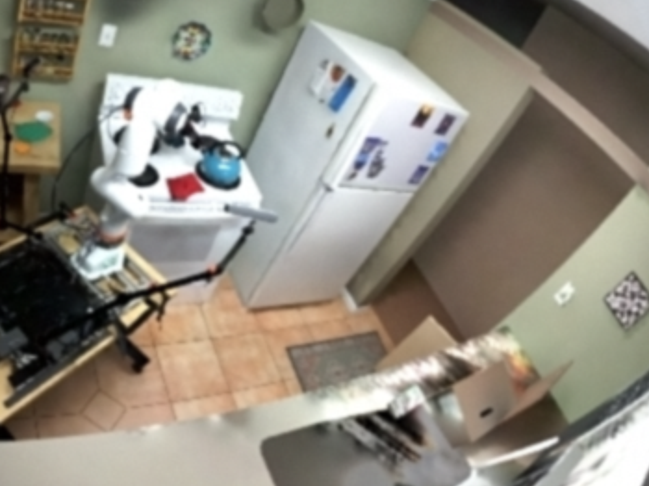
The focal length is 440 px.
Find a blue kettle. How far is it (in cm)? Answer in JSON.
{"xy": [216, 169], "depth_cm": 204.7}
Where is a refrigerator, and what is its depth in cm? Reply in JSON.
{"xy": [312, 258], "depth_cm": 253.5}
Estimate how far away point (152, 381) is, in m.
2.16
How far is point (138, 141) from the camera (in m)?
1.34
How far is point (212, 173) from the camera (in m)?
2.06
